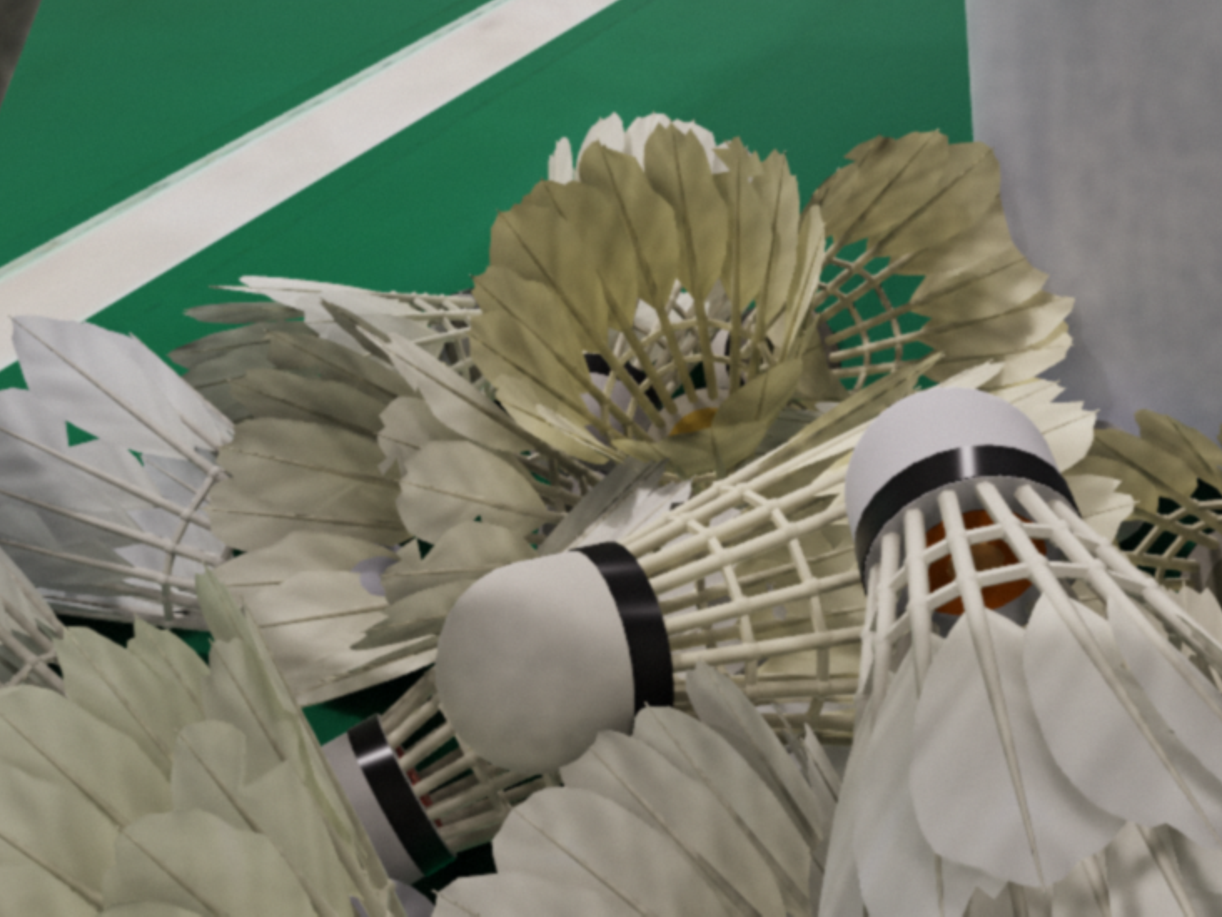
Operator: Set the gripper width for the cream shuttlecock at <568, 231>: how wide is it?
Robot: 5.8 cm.
